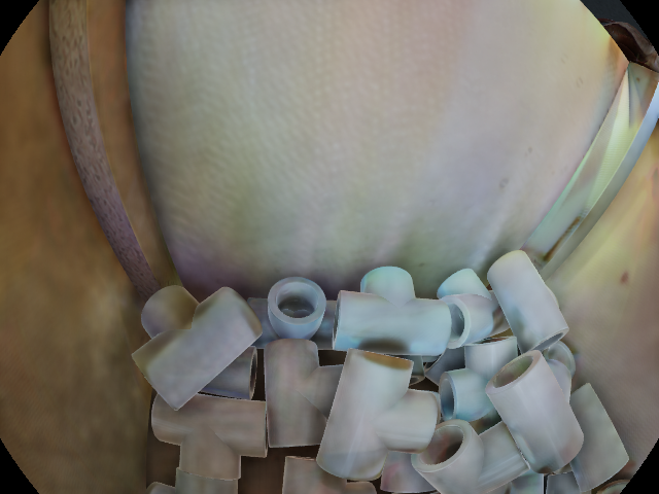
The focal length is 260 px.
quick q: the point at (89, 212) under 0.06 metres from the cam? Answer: No
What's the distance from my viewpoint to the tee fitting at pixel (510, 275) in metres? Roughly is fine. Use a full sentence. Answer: The estimated depth of the tee fitting at pixel (510, 275) from the camera is 0.13 metres.
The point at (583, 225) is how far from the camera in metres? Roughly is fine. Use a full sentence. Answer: The z-distance from the camera to the point at (583, 225) is 0.11 metres.
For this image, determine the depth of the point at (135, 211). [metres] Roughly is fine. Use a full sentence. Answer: The distance from the camera to the point at (135, 211) is 0.09 metres.
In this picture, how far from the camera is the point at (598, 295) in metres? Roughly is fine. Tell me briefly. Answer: The point at (598, 295) is at a depth of 0.10 metres.
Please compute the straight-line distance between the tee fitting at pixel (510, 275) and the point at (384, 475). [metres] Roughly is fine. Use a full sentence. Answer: The direct distance between the tee fitting at pixel (510, 275) and the point at (384, 475) works out to 0.14 metres.
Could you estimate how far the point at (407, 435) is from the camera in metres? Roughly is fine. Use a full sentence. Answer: From the look of it, the point at (407, 435) is 0.09 metres from the camera.
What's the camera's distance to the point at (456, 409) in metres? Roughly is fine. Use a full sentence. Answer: The estimated depth of the point at (456, 409) from the camera is 0.11 metres.
